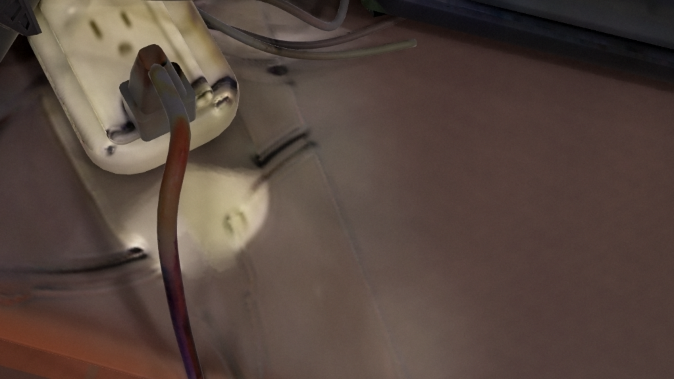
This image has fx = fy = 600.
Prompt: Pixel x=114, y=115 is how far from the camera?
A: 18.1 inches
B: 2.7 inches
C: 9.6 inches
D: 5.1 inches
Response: C

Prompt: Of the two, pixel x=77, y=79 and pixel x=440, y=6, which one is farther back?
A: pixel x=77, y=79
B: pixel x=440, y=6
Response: B

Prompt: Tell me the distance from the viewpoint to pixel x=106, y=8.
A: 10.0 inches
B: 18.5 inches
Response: A

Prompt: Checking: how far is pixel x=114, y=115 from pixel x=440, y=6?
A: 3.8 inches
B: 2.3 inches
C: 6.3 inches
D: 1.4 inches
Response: C

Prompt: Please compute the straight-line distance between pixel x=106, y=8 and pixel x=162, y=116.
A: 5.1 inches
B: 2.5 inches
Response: B

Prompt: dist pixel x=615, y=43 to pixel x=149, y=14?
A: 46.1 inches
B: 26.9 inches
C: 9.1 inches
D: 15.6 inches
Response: C

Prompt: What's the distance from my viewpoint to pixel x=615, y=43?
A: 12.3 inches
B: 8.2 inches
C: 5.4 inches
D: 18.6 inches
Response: A

